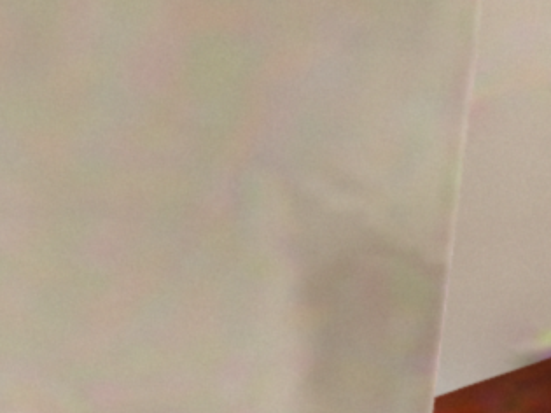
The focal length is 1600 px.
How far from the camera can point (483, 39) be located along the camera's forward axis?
0.612 feet

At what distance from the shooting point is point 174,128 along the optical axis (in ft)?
0.387

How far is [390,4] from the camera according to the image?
0.111m

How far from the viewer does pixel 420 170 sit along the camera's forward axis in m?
0.121

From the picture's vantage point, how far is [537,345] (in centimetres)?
22.1

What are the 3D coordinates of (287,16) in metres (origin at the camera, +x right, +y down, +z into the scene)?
(0.001, -0.013, 0.111)

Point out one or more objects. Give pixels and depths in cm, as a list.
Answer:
- large wooden block (20, 86): 11.5 cm

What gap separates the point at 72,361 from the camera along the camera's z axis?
0.441 feet

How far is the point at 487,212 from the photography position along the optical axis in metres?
0.204

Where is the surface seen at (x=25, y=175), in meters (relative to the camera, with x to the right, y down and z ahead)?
(-0.019, -0.002, 0.121)

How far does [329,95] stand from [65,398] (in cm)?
3.9

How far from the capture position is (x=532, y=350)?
221 mm
